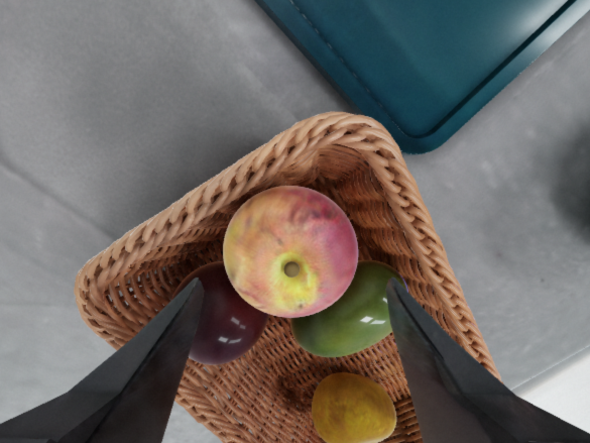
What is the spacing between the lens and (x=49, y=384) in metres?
0.27

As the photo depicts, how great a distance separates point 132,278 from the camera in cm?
17.0

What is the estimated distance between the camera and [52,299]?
22.9cm

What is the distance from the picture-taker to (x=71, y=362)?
0.834ft

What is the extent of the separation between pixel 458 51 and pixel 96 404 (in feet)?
0.75

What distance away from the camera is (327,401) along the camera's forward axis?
0.663ft

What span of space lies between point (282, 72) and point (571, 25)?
6.41 inches

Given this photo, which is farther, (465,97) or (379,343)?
(379,343)

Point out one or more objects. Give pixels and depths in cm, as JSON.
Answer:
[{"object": "golden yellow fruit", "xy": [354, 399], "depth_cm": 19.7}]

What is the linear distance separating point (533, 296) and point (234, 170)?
266mm

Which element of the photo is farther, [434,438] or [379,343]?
[379,343]

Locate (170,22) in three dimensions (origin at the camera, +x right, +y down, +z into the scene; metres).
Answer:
(-0.071, -0.114, 0.160)

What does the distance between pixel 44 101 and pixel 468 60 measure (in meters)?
0.26

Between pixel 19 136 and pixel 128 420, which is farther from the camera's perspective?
pixel 19 136

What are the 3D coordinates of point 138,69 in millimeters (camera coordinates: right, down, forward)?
(-95, -92, 169)

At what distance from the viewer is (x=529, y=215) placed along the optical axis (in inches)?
7.86

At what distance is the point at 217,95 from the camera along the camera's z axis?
173 mm

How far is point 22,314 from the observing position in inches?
9.23
